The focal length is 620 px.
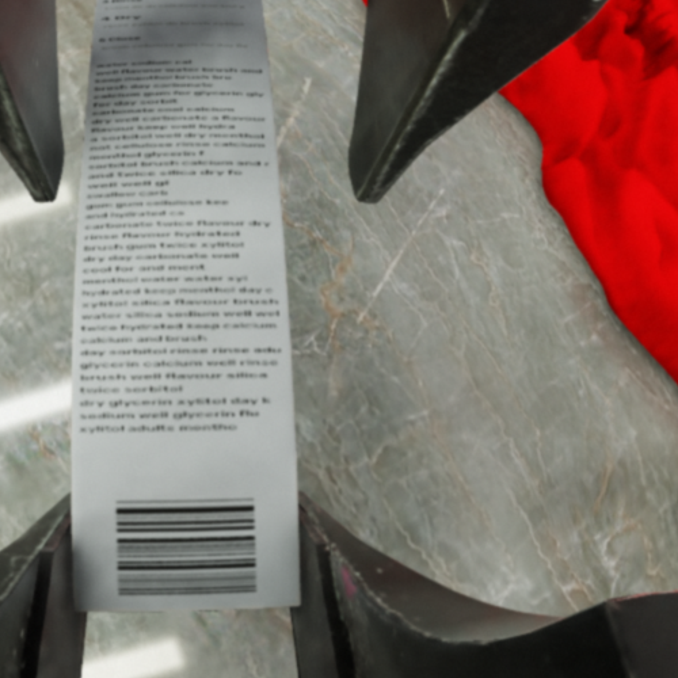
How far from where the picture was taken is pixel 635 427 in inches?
11.99

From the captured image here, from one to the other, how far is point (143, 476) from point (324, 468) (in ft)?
0.509

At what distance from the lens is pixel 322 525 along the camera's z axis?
0.360 feet

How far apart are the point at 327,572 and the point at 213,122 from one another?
98 millimetres

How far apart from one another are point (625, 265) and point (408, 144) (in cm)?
23.1

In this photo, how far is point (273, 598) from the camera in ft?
0.351

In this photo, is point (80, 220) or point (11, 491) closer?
point (80, 220)

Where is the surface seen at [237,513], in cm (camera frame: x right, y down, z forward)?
(-1.8, 3.2, 11.0)

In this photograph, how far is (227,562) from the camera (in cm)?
10.7

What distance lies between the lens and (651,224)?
0.294 m

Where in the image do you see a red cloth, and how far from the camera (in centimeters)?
[620,102], 31.7 centimeters

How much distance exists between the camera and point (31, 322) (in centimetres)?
24.5

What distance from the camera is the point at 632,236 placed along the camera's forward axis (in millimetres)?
299

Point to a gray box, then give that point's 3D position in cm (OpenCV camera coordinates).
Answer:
[182, 521], at (-2.8, 3.3, 10.7)

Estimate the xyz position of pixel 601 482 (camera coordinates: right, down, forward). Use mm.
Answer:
(135, 67, 290)

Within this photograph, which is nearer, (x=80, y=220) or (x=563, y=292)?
(x=80, y=220)

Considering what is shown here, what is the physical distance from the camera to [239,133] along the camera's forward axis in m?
0.133

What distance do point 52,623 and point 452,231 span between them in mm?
268

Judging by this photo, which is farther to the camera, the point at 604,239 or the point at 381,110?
the point at 604,239
